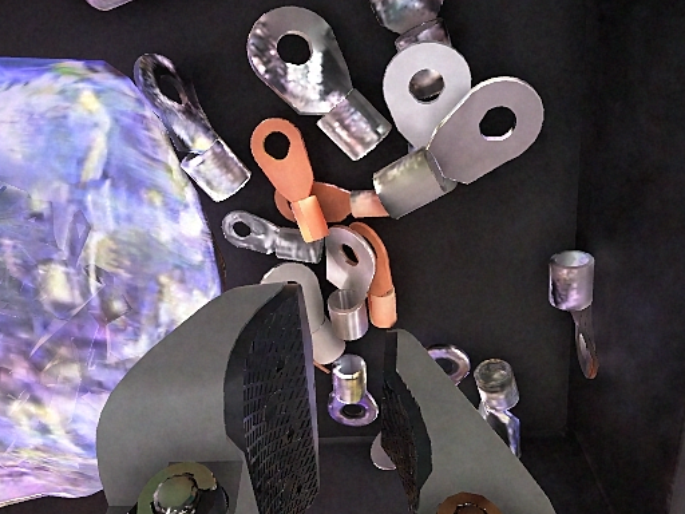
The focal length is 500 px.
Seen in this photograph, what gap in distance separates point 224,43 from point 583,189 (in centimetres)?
11.4

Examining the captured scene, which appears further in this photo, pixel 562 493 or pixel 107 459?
pixel 562 493

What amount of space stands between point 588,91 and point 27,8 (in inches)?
6.20

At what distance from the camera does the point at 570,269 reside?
0.150 m

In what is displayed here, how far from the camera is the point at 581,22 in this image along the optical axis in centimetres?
12.6

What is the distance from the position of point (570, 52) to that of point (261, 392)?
11.7 cm

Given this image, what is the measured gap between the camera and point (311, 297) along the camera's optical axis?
177 mm

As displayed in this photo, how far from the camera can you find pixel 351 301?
0.181 meters

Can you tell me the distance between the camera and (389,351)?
9.8 cm

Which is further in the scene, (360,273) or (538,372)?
(538,372)

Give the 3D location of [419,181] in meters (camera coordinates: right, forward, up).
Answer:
(0.020, 0.127, 0.019)

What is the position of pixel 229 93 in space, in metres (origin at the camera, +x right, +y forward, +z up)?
(-0.033, 0.151, 0.048)

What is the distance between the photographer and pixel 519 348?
0.189 meters

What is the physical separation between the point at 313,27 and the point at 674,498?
0.522 ft

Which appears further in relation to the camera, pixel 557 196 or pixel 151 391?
pixel 557 196

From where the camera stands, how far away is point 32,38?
5.94 inches

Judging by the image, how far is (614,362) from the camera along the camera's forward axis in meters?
0.153

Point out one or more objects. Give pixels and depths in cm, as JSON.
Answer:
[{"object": "copper terminal", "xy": [295, 188], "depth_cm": 15.3}]
